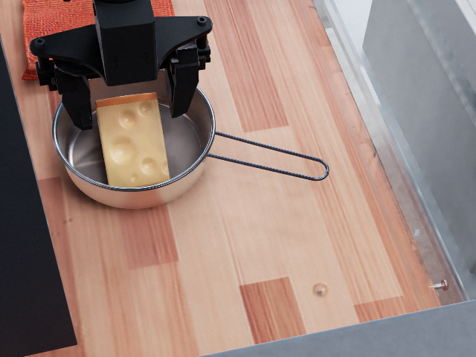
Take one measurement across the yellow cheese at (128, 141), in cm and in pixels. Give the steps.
True size ≈ 3.8 cm
Opposite edges: (101, 146), (163, 136)
Size in pixels = √((163 - 101)² + (146 - 136)²) = 63 px
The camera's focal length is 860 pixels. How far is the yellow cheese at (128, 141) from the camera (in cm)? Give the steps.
Distance = focal length × true size / size in pixels = 860 × 3.8 / 63 = 51.9 cm
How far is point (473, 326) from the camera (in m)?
0.25
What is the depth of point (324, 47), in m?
0.61
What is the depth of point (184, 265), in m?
0.51
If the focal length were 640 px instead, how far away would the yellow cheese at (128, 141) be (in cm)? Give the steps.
Distance = focal length × true size / size in pixels = 640 × 3.8 / 63 = 38.6 cm
